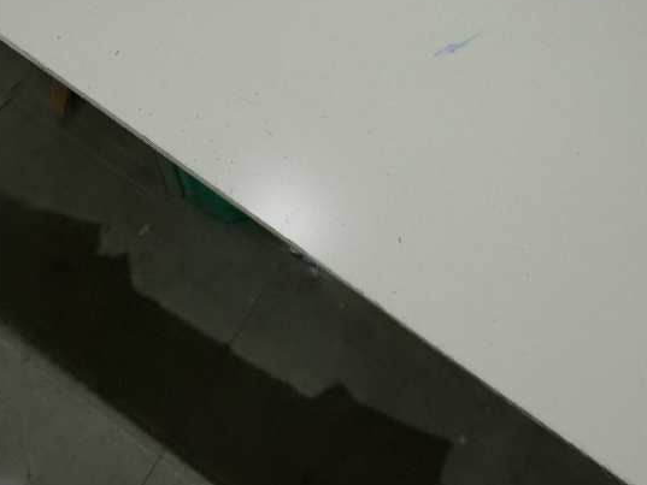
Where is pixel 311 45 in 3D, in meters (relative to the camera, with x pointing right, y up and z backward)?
(-0.025, 0.365, -0.954)

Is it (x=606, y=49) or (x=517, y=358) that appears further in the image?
(x=606, y=49)

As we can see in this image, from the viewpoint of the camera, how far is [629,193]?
41.61 inches

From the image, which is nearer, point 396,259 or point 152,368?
point 396,259

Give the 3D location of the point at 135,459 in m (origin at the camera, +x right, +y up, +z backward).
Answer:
(-0.499, -0.570, -1.366)

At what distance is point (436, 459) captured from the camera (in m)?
1.61

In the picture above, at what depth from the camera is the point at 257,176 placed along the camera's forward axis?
83.8 cm

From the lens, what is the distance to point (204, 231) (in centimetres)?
161.3

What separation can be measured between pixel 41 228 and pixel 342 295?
3.076 feet

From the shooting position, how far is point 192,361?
1.48 metres

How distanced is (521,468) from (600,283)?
937 millimetres

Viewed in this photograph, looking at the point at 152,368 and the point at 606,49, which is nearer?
the point at 606,49

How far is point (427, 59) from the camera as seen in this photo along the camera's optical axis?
102.2 centimetres

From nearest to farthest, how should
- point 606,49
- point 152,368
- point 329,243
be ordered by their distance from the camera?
point 329,243 < point 606,49 < point 152,368

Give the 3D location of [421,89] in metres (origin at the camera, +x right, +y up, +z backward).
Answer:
(0.177, 0.287, -0.994)

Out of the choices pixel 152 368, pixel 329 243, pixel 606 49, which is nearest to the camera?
pixel 329 243

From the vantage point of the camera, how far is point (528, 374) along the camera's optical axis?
2.856 feet

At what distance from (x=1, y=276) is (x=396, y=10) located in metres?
1.24

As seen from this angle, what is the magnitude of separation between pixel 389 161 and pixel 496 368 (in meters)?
0.37

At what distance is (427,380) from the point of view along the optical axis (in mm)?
1683

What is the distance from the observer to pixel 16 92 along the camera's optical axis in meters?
1.56

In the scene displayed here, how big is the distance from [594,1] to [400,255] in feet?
2.65

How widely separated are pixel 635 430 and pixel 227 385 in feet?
3.19
